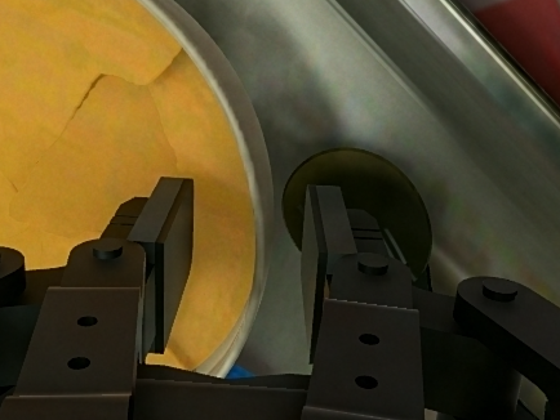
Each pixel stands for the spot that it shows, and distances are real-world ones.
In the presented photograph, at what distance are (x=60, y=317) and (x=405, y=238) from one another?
12.1 cm

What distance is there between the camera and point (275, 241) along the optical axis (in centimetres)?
21.3

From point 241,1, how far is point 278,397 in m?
0.129

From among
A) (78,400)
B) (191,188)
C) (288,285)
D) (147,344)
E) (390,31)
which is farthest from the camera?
(288,285)

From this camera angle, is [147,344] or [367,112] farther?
[367,112]

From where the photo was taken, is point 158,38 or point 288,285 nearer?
point 158,38

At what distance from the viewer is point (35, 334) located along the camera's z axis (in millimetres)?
87

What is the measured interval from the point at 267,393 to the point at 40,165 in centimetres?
9.2

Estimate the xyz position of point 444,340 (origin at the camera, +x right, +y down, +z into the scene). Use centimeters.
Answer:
(2.4, 1.9, 11.4)

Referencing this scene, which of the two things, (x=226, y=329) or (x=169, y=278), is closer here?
(x=169, y=278)

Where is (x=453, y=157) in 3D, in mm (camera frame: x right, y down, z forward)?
(43, -13, 192)

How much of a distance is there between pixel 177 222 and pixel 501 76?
0.078m

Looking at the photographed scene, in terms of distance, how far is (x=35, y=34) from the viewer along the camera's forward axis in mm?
153

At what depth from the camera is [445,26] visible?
16.5 cm

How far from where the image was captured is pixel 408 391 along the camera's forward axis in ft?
0.267

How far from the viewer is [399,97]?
7.49 inches

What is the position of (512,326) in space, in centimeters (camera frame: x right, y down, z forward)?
(3.2, 1.6, 10.6)

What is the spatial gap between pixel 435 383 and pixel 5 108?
0.106 m

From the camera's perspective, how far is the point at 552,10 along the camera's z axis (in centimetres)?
17.6

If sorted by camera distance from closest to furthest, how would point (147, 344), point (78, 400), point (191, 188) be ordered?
point (78, 400), point (147, 344), point (191, 188)

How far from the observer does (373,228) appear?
0.149 meters

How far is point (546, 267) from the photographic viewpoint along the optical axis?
195mm

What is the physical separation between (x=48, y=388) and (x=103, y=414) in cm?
1.0
